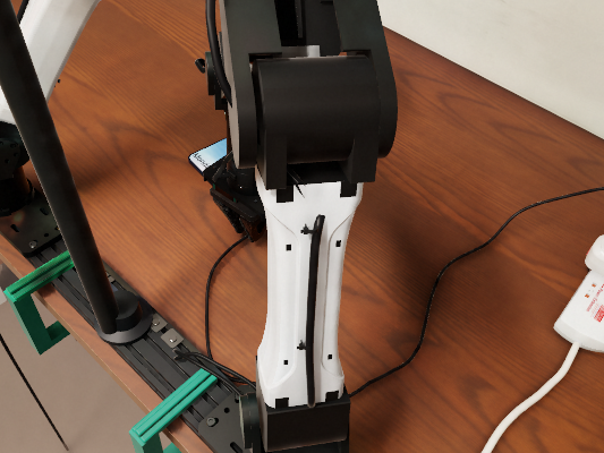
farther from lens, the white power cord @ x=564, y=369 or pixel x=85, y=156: pixel x=85, y=156
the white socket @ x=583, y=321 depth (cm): 71.0
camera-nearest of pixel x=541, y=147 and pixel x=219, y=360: pixel x=219, y=360
